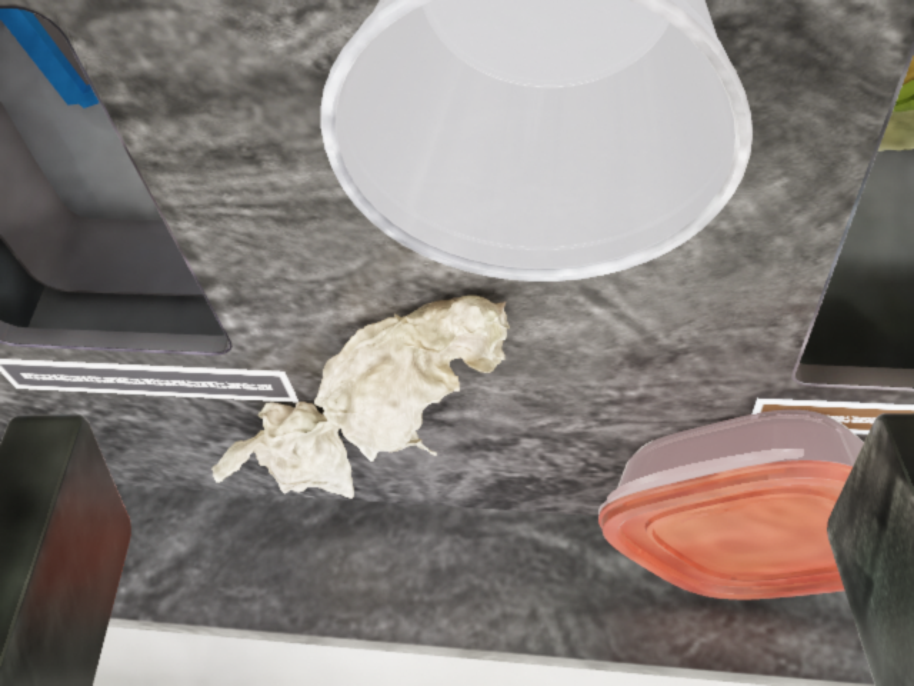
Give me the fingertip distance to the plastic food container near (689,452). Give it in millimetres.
437 millimetres
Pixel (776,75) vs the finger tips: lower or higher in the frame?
Higher
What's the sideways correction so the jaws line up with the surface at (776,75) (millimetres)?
Right by 107 millimetres
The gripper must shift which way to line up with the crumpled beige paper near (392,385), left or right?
Left
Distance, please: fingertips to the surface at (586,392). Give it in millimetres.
424 millimetres
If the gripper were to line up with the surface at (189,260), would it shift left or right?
Left
